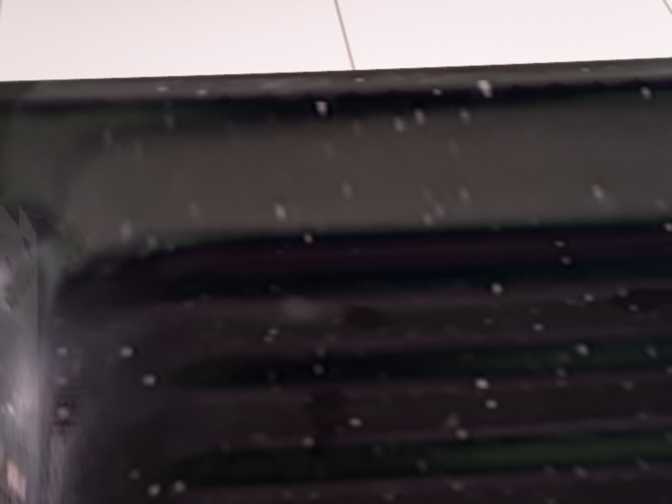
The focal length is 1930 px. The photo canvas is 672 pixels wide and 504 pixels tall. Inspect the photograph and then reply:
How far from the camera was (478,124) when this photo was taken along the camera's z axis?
468 millimetres

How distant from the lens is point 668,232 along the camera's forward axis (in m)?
0.470

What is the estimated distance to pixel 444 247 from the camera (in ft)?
1.521

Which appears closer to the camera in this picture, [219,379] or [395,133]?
[219,379]

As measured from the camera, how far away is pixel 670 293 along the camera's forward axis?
0.459 meters

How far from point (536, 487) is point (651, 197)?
0.088 meters

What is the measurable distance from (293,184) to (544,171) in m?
0.061

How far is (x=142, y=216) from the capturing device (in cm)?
46.0

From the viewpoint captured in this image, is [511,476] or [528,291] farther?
[528,291]

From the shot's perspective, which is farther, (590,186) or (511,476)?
(590,186)

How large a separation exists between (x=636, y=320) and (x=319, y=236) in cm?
7.8

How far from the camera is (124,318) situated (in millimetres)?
447

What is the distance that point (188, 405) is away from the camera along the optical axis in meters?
0.432

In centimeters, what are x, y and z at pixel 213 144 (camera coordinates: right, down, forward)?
(-2.9, -2.6, 46.1)

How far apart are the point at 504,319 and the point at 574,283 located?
0.071ft

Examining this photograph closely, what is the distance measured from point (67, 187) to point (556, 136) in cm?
11.9

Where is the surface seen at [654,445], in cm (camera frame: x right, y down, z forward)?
(7.1, 4.3, 43.1)

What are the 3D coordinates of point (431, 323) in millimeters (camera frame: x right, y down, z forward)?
(22, 17, 449)

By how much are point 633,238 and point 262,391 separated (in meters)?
0.101

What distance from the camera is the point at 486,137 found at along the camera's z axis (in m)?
0.468

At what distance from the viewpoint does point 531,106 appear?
47.0cm
